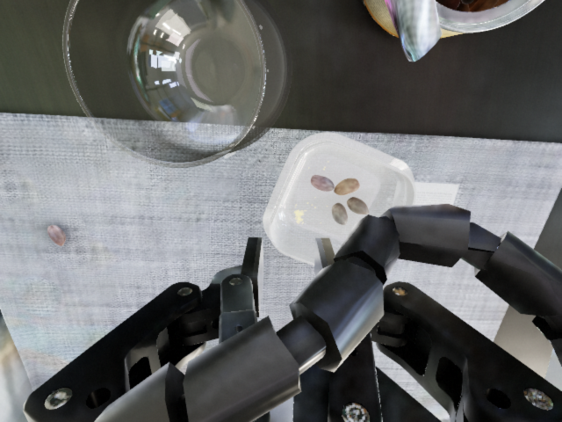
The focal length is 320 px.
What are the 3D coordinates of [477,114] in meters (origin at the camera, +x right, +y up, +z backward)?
(0.134, 0.066, -0.221)

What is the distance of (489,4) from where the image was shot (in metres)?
0.167

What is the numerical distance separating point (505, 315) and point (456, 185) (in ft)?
0.468

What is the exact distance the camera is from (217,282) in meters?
0.134

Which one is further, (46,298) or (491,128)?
(46,298)

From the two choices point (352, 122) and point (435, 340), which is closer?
point (435, 340)

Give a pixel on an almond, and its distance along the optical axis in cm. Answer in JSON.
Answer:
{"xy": [323, 185], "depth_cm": 22.9}

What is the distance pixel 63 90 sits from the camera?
0.216 metres

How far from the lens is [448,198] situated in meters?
0.244

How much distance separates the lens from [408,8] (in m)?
0.133

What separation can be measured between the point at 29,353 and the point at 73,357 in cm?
4.0

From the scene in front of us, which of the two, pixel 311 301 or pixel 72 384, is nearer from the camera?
pixel 311 301

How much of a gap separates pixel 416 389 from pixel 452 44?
0.312m

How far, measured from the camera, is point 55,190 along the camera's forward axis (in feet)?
0.796

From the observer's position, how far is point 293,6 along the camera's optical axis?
19.6 cm

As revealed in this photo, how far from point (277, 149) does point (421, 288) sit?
0.563ft

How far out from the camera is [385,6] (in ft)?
0.556

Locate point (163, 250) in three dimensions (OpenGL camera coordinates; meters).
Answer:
(-0.095, -0.032, -0.263)
